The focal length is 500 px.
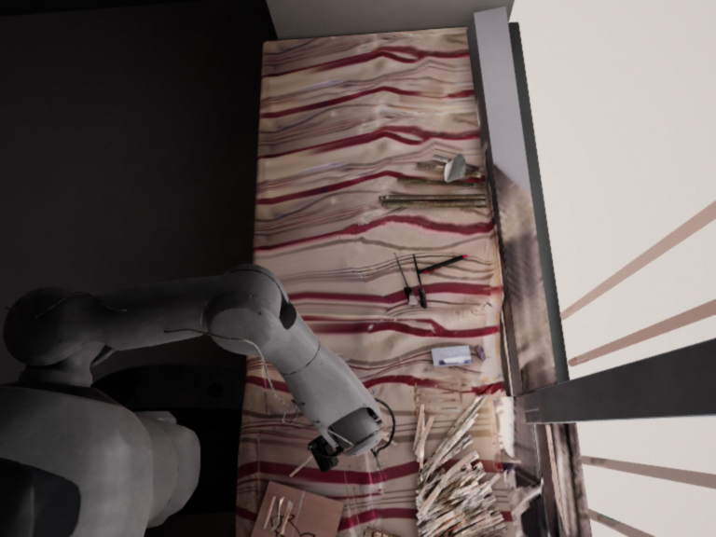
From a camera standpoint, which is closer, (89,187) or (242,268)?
(242,268)

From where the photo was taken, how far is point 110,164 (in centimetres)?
233.4

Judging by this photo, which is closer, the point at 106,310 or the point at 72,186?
the point at 106,310

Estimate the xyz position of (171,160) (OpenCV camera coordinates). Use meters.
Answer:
(-0.864, -0.498, 2.314)

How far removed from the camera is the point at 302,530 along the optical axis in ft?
3.682

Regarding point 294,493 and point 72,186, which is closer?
point 294,493

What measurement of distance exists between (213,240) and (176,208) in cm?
24.0

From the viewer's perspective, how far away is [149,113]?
2405mm

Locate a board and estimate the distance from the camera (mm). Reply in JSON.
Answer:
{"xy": [300, 521], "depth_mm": 1129}

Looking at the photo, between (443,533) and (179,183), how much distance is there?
182.5cm

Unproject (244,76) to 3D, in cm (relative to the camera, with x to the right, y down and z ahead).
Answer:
(-54.9, -92.9, 242.6)

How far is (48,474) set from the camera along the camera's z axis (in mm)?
622

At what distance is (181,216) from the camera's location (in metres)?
2.221

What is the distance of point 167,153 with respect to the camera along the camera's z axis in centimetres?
232.8

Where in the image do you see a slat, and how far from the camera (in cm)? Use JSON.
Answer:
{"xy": [461, 203], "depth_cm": 133.0}

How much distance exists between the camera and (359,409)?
34.94 inches

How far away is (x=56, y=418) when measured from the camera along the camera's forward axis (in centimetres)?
65.9

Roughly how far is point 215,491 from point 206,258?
0.928 metres

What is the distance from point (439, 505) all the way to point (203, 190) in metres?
1.685

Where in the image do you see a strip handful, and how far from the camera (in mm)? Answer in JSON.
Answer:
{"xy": [445, 444], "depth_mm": 1155}
